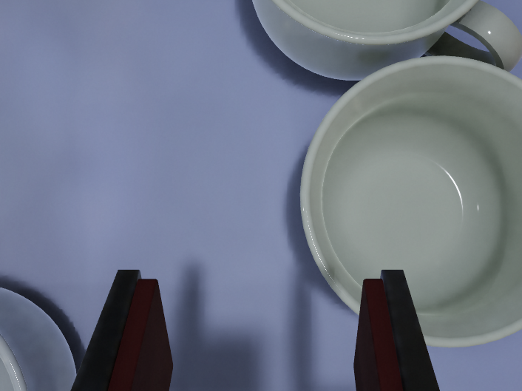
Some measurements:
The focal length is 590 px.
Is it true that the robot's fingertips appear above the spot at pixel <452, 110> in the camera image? no
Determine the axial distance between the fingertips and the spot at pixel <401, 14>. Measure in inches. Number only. 6.5
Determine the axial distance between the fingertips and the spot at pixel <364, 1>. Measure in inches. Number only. 6.6
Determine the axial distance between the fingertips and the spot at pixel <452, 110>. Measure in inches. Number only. 4.5
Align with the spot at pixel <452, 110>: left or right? right
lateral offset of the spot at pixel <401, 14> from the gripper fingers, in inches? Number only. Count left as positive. -2.0
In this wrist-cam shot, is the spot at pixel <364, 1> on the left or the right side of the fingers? right
